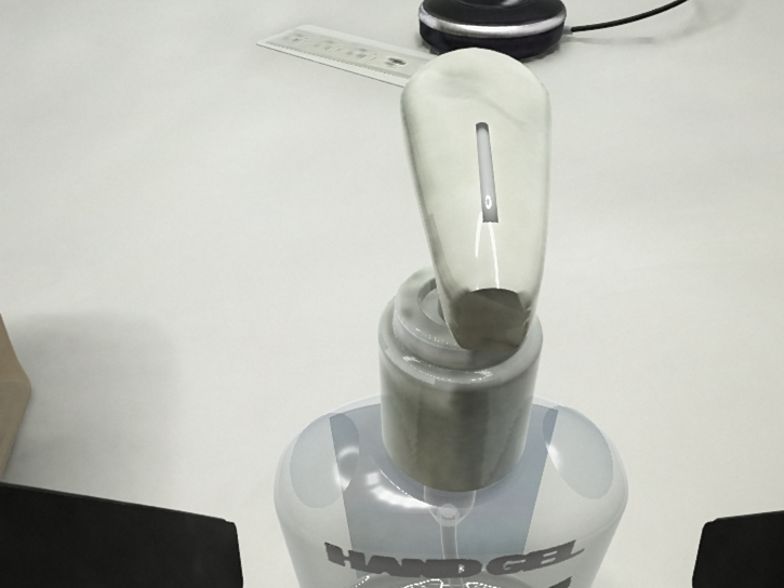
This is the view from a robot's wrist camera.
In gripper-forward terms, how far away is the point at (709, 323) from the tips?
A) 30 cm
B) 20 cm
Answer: B) 20 cm
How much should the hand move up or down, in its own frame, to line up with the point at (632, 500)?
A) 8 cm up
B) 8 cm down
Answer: B) 8 cm down
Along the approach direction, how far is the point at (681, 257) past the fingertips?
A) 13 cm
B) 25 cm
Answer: B) 25 cm
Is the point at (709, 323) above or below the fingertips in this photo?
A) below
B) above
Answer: B) above
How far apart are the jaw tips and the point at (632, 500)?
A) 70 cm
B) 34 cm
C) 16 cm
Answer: C) 16 cm
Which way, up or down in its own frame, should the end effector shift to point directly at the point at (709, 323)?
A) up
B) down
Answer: B) down
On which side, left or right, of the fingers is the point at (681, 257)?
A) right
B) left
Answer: A) right
